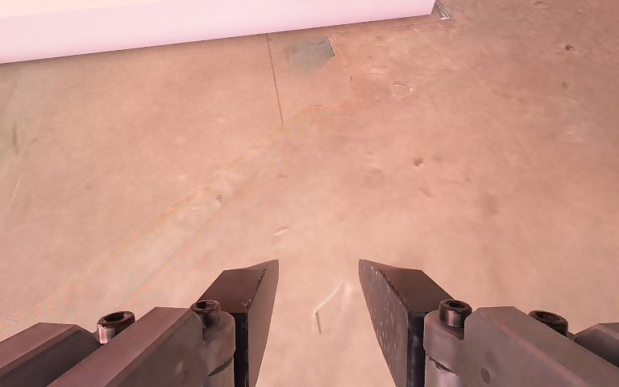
camera-to-spot at pixel <90, 24> distance (mm):
265
camera-to-spot at pixel <180, 338> distance (mm):
39
camera-to-spot at pixel <264, 282> distance (mm):
82
camera-to-spot at pixel <358, 13> distance (mm):
304
camera-to-spot at pixel <236, 376> distance (mm):
60
